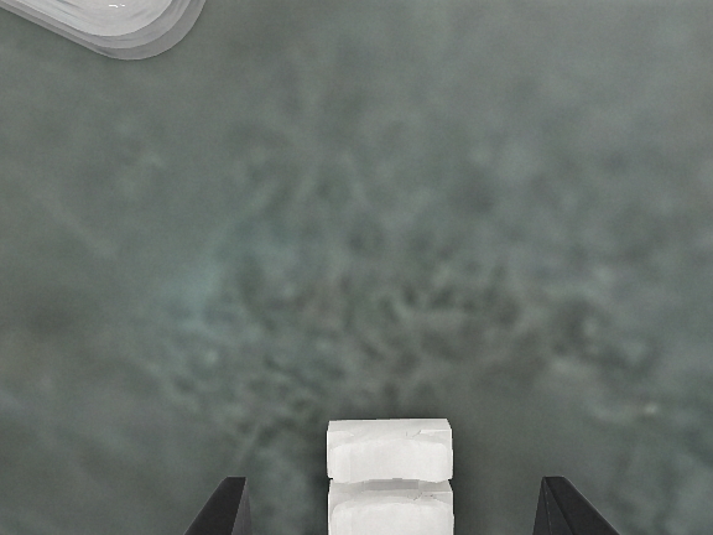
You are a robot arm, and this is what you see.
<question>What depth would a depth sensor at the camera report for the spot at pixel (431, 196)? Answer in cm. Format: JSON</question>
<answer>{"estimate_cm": 14.1}</answer>
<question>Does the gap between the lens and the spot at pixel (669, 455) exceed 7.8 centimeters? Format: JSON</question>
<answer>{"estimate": true}</answer>
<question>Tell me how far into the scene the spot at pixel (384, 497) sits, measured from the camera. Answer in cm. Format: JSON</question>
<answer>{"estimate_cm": 13.3}</answer>
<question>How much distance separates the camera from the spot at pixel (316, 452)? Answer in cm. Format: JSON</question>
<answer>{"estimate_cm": 14.3}</answer>
